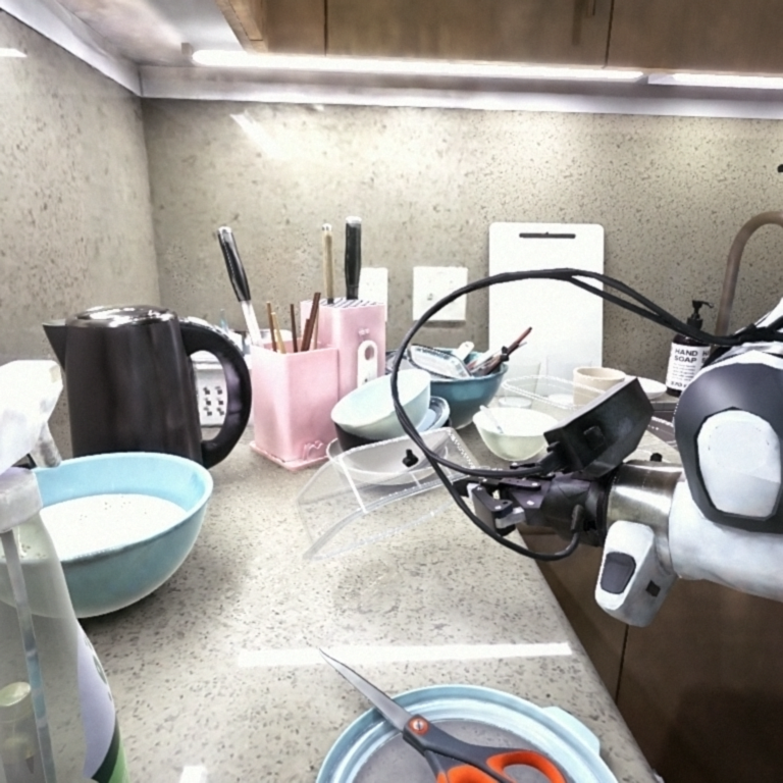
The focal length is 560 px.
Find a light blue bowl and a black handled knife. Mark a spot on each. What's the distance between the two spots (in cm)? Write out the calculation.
Light blue bowl: at (153, 562), depth ~ 47.6 cm
Black handled knife: at (351, 244), depth ~ 89.7 cm
Offset in the image plane ~ 40.6 cm
Depth offset = 89.7 - 47.6 = 42.1 cm
Straight-line distance = sqrt(offset in the image plane**2 + depth offset**2) = sqrt(40.6**2 + 42.1**2) = 58.5 cm
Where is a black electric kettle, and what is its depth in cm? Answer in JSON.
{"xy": [107, 353], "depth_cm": 61.7}
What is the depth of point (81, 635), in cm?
26.6
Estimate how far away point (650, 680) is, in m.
0.82
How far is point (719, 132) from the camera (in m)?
1.19
